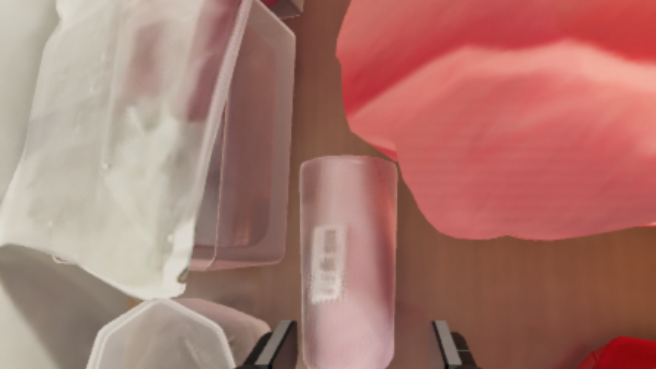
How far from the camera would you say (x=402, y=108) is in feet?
0.45

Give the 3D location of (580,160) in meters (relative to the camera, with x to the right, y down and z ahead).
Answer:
(0.080, -0.007, 0.103)

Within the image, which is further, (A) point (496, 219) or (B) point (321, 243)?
(B) point (321, 243)

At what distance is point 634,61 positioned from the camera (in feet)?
0.29

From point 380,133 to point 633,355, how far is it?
0.15m

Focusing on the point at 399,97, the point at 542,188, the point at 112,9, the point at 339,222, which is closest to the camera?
the point at 542,188

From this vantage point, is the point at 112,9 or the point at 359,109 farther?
the point at 112,9

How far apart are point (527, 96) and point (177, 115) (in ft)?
0.50

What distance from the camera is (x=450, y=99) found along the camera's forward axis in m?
0.12

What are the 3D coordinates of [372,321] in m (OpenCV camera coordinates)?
(0.023, 0.067, 0.173)

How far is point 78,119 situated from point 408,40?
0.579 ft

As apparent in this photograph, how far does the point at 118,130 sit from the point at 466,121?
160 mm

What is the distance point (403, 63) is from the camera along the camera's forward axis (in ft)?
0.44

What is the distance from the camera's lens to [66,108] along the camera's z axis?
0.727 feet

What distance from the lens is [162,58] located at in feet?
0.60

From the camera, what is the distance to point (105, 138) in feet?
0.62

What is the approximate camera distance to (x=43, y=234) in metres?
0.21
